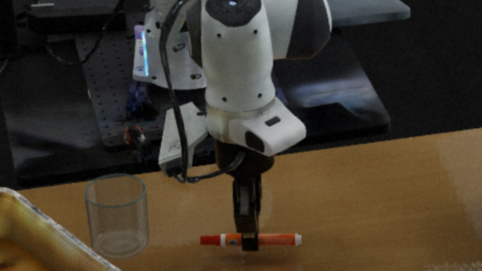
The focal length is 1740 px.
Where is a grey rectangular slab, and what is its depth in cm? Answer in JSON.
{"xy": [360, 4], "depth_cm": 303.3}
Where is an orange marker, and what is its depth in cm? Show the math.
Position in the image: (292, 242)
Edge pixels: (259, 239), (301, 239)
Size in the image = 301 - 259 = 42 px
Actual size: about 5.5 cm
Distance = focal length * actual size / size in the image = 1740 * 5.5 / 42 = 227.9 cm
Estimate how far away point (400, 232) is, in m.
2.330
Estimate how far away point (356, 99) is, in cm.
279.4
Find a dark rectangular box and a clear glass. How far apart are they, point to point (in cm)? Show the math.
Dark rectangular box: pixel (60, 20), depth: about 303.8 cm
Clear glass: pixel (115, 226), depth: about 228.0 cm
Difference across the image: about 35.2 cm
Depth difference = 303.8 - 228.0 = 75.8 cm
Straight-line distance = sqrt(difference across the image^2 + depth difference^2) = sqrt(35.2^2 + 75.8^2) = 83.6 cm
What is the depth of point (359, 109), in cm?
276.6
